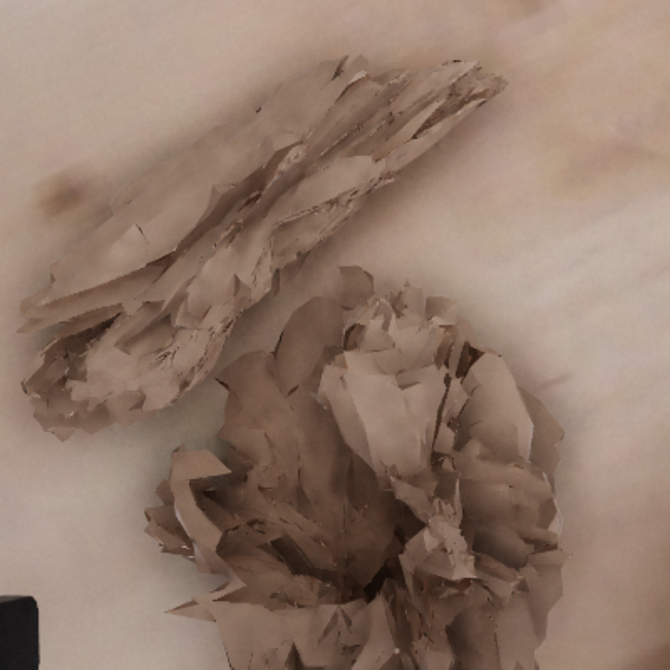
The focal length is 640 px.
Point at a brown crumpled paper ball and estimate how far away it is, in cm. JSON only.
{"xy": [454, 553], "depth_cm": 8.4}
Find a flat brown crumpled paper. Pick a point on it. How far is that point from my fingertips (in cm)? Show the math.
Where the fingertips would meet: pixel (351, 616), depth ≈ 8.0 cm
Flat brown crumpled paper: pixel (166, 332), depth ≈ 9.9 cm
Forward = object depth - fingertip depth = 9.9 - 8.0 = 1.9 cm
Right of the fingertips ≈ -2.9 cm
Down from the fingertips ≈ -3.6 cm
Straight-line distance = sqrt(forward^2 + right^2 + down^2) = sqrt(1.9^2 + (-2.9)^2 + (-3.6)^2) = 5.0 cm
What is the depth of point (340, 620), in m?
0.093
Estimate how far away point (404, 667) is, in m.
0.085
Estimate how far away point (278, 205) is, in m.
0.100
